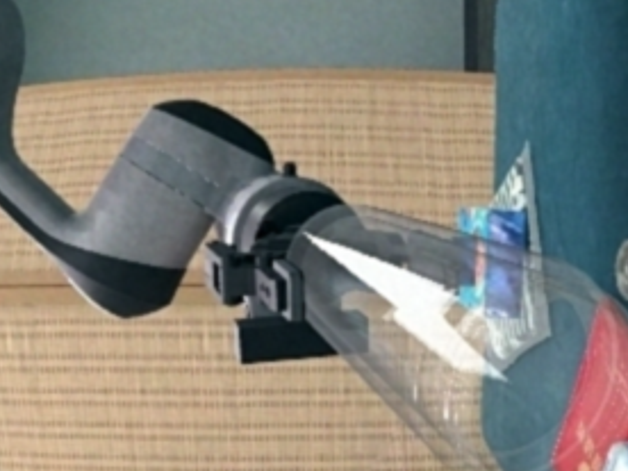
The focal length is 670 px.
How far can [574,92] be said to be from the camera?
0.666 meters

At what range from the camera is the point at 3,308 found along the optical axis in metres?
1.141

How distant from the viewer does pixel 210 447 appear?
46.25 inches

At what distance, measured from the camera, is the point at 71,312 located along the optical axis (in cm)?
115.5

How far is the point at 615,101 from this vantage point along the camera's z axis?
1.863 ft

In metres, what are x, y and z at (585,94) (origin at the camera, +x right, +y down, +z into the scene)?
(0.274, -0.150, 0.636)

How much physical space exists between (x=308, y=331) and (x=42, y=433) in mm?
929

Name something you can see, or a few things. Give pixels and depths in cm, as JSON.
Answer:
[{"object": "clear cylindrical container", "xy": [551, 340], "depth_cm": 21.2}, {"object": "striped cloth package", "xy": [506, 199], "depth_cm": 87.6}]

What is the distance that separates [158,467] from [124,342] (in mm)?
245

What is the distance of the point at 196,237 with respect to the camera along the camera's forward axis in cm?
51.5

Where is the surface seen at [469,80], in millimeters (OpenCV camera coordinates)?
(316, -323, 1327)

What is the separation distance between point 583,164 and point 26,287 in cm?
94.7

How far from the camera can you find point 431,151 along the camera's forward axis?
4.229ft

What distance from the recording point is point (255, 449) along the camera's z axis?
3.868 feet
